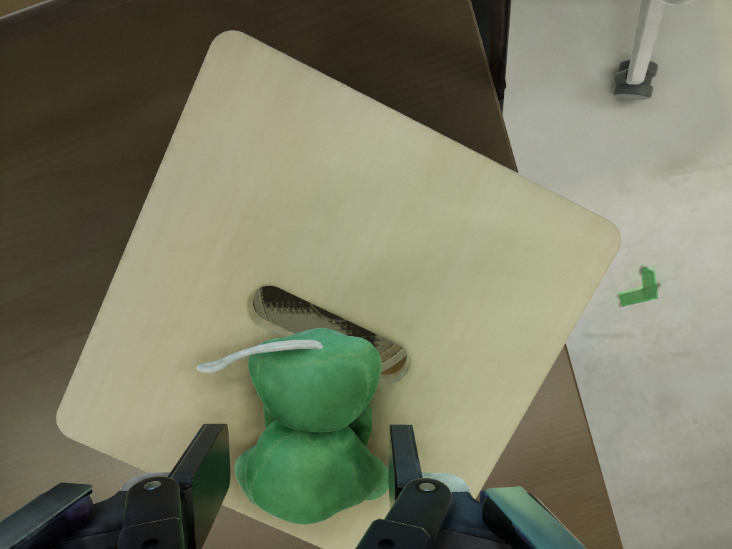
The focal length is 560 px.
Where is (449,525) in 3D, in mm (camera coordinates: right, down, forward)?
(19, 57, 128)

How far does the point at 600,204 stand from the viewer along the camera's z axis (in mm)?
997

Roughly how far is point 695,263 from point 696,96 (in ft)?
0.96

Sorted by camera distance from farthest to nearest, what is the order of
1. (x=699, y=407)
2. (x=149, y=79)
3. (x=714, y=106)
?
(x=699, y=407), (x=714, y=106), (x=149, y=79)

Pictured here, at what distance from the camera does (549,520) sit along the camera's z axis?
0.12 metres

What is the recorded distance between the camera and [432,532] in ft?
0.39

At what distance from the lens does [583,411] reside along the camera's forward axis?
0.31 m

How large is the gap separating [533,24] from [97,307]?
0.88 meters

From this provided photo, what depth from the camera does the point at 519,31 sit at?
0.94 m

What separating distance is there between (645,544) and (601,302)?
1.685 feet

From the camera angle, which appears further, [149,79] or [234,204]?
[149,79]

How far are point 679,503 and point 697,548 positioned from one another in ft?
0.36

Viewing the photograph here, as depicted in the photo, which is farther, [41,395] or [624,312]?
[624,312]

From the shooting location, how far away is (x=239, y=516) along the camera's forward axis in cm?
32.4

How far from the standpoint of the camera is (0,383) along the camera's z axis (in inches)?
12.16

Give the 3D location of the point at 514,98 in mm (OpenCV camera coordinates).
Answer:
(255, -302, 962)

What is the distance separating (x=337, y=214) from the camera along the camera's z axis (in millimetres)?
184
